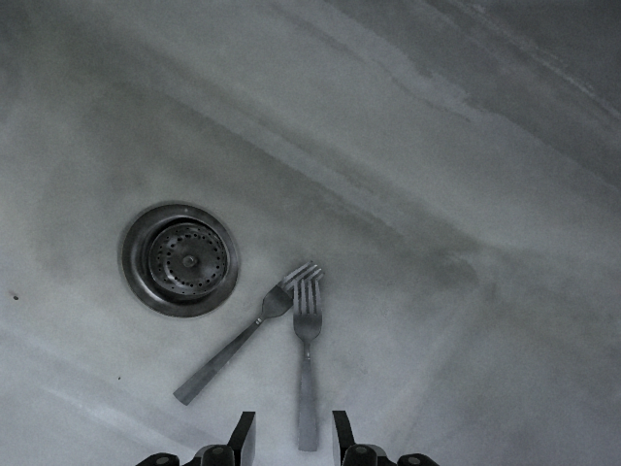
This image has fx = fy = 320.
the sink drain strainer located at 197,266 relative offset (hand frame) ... left by 4.5 inches; up by 3.6 inches; forward by 6.7 inches
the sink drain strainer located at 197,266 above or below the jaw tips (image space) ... above
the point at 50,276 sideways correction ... left by 9.5 inches
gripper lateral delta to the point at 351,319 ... right by 1.9 inches
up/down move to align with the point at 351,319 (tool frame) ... up by 1.5 inches
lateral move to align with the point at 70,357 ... left by 9.1 inches
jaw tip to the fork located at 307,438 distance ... 7.5 inches
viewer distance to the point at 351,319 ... 12.4 inches
